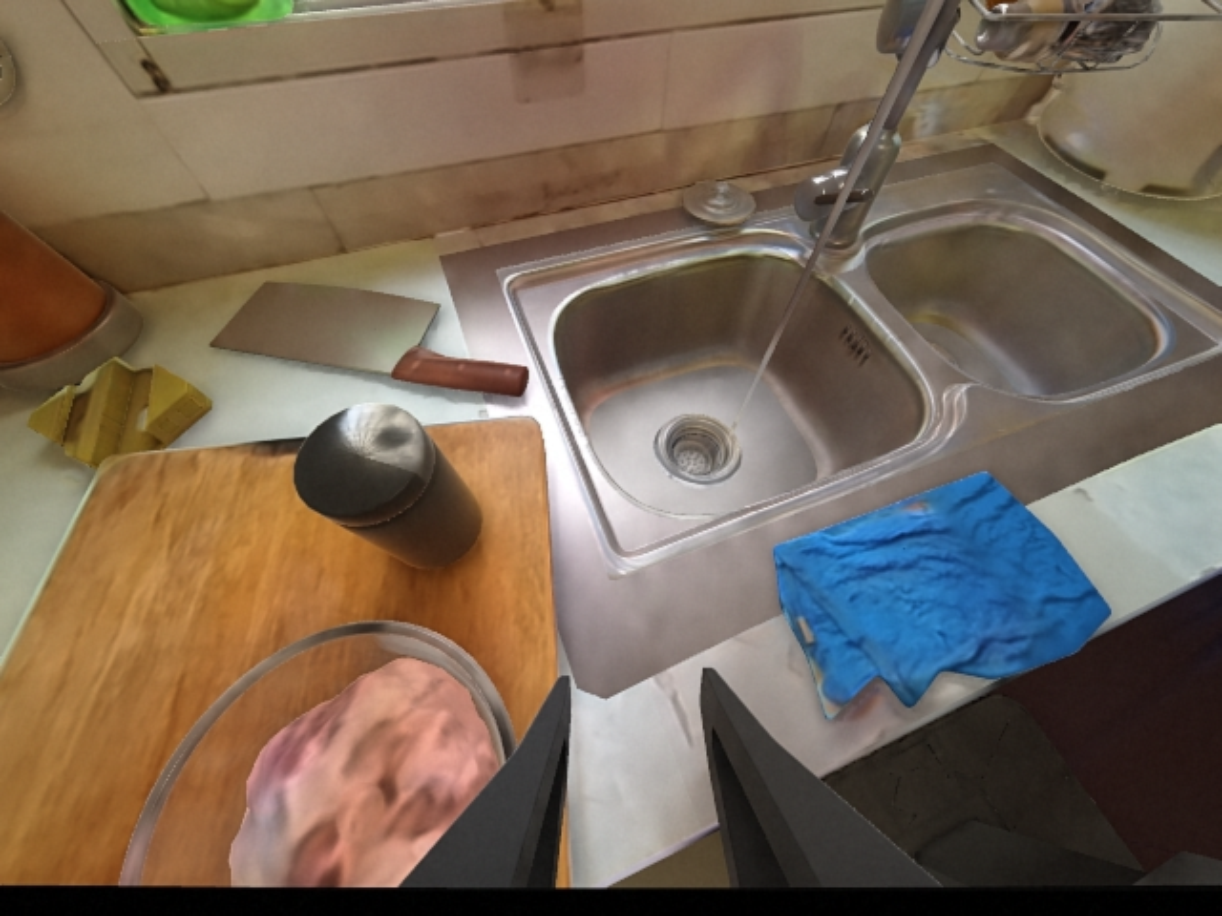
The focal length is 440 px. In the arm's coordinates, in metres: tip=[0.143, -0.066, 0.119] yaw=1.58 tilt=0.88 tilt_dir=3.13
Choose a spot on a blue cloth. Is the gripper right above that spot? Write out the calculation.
Blue cloth: pixel (1001, 567)
Spot straight below the gripper: (617, 697)
Offset right in the picture ~ 0.273 m
Offset up in the picture ~ 0.079 m
Picture right, in the arm's axes = (cos(yaw), sin(yaw)) = (cos(1.58), sin(1.58)) = (-0.009, 1.000)
Picture up, in the arm's axes = (-sin(yaw), cos(yaw)) = (-1.000, -0.009)
Move = offset right * picture right + offset up * picture up = 0.273 * (-0.009, 1.000) + 0.079 * (-1.000, -0.009) = (-0.081, 0.272) m
Goal = tip + move = (0.143, -0.066) + (-0.081, 0.272) = (0.062, 0.206) m
Length of the move = sqrt((-0.081)**2 + 0.272**2) = 0.284 m
Lined up (within 0.02 m)? 0.284 >= 0.02, so no
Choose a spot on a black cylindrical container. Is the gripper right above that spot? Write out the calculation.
Black cylindrical container: pixel (337, 466)
Spot straight below the gripper: (617, 697)
Offset right in the picture ~ -0.131 m
Offset up in the picture ~ 0.089 m
Picture right, in the arm's axes = (cos(yaw), sin(yaw)) = (cos(1.58), sin(1.58)) = (-0.009, 1.000)
Picture up, in the arm's axes = (-sin(yaw), cos(yaw)) = (-1.000, -0.009)
Move = offset right * picture right + offset up * picture up = -0.131 * (-0.009, 1.000) + 0.089 * (-1.000, -0.009) = (-0.088, -0.132) m
Goal = tip + move = (0.143, -0.066) + (-0.088, -0.132) = (0.055, -0.198) m
Length of the move = sqrt((-0.088)**2 + (-0.132)**2) = 0.159 m
Lined up (within 0.02 m)? 0.159 >= 0.02, so no
